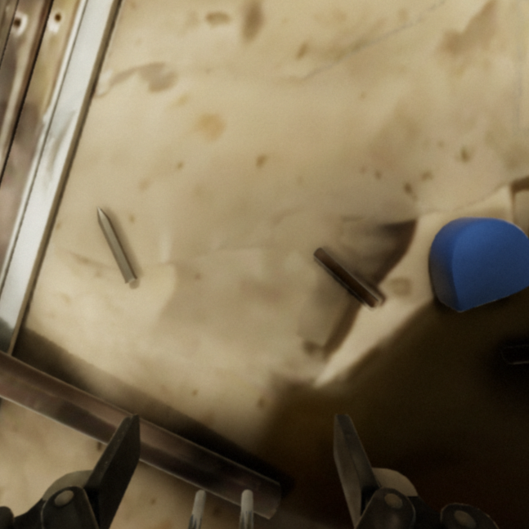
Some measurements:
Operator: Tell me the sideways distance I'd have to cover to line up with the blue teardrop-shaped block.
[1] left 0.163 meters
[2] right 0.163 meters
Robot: 2
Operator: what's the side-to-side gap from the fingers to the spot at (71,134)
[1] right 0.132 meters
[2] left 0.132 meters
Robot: 2
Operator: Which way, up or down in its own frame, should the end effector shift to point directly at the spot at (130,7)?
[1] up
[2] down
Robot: 1
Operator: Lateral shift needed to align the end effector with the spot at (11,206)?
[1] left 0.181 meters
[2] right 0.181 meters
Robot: 1
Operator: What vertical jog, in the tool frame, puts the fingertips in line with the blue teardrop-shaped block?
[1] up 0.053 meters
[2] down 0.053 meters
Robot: 1
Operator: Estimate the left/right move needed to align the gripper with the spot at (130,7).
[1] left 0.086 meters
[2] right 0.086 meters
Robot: 1
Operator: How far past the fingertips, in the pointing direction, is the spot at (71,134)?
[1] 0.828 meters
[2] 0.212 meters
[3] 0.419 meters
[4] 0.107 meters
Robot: 4
